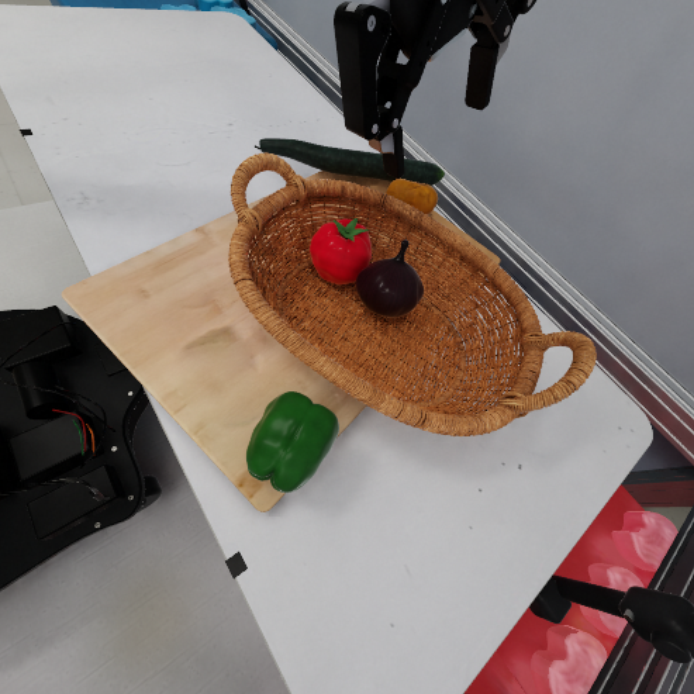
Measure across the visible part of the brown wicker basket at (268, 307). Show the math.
Actual span ≈ 37.8 cm
Opposite edges: (232, 203), (547, 408)
Span in pixels = √((547 - 232)² + (408 - 203)²) = 376 px
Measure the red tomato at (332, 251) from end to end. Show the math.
Actual span ≈ 7.9 cm
Opposite edges: (311, 253), (371, 249)
Span in pixels = √((371 - 311)² + (253 - 249)²) = 60 px
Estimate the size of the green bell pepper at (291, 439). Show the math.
Actual span ≈ 8.4 cm
Opposite edges: (269, 479), (312, 402)
Span in pixels = √((312 - 269)² + (479 - 402)²) = 88 px
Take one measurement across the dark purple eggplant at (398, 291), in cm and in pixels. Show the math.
Actual span ≈ 7.7 cm
Opposite edges: (376, 260), (412, 310)
Span in pixels = √((412 - 376)² + (310 - 260)²) = 62 px
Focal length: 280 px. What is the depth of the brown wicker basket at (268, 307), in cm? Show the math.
Depth = focal length · actual span / span in pixels = 280 · 37.8 / 376 = 28.1 cm
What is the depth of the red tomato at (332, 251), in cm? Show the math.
Depth = focal length · actual span / span in pixels = 280 · 7.9 / 60 = 36.9 cm
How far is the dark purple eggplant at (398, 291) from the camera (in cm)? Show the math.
Depth = focal length · actual span / span in pixels = 280 · 7.7 / 62 = 34.8 cm
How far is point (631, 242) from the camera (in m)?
0.513
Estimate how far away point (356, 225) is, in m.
0.355
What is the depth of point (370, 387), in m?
0.259
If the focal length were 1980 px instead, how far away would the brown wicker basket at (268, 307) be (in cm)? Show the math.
Depth = focal length · actual span / span in pixels = 1980 · 37.8 / 376 = 199.1 cm
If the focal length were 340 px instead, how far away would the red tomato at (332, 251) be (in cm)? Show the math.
Depth = focal length · actual span / span in pixels = 340 · 7.9 / 60 = 44.8 cm
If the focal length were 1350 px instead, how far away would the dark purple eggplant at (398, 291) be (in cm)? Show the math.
Depth = focal length · actual span / span in pixels = 1350 · 7.7 / 62 = 167.7 cm
